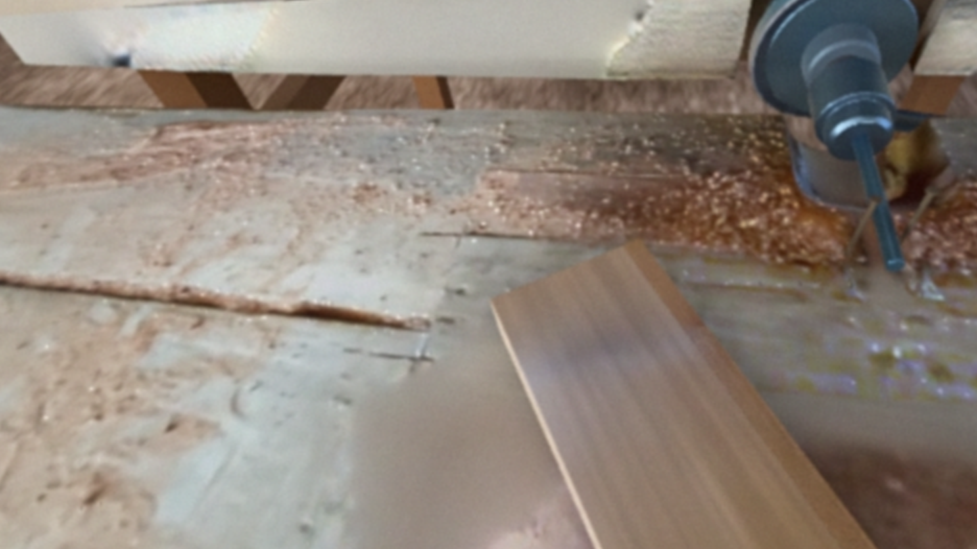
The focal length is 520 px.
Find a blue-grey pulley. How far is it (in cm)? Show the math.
Pixel: (816, 52)
Edges: (768, 49), (892, 79)
Apparent size = √((892 - 768)² + (79 - 49)²) = 128 px
Real size ≈ 8.8 cm
Distance = focal length × real size / apparent size = 520 × 8.8 / 128 = 35.8 cm
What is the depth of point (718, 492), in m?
0.183
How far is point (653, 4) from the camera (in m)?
0.399
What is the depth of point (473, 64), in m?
0.467
